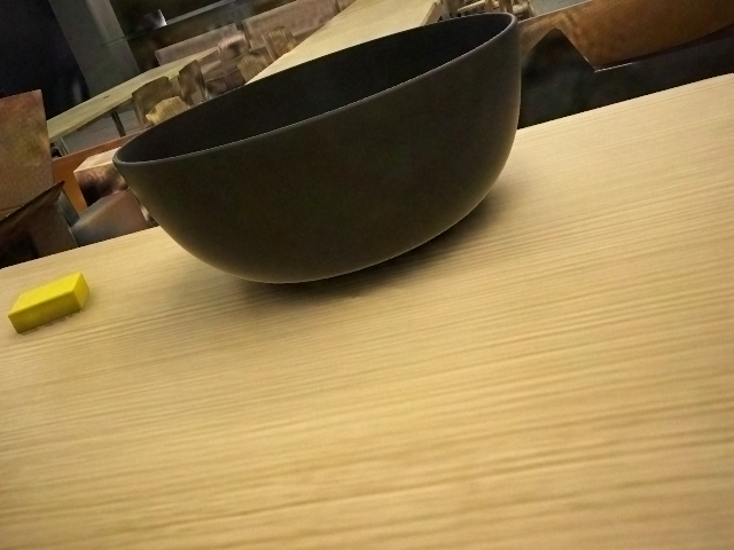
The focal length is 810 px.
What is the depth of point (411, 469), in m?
0.187
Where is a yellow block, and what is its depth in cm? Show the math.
Location: (51, 295)
Endpoints: (9, 318), (88, 287)
Apparent size = √((88 − 9)² + (318 − 287)²) = 85 px
True size ≈ 4.1 cm
Distance = focal length × true size / apparent size = 810 × 4.1 / 85 = 39.1 cm
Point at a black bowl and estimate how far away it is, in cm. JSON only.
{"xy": [438, 116], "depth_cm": 26.6}
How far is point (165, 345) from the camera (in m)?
0.307
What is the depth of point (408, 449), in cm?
19.4
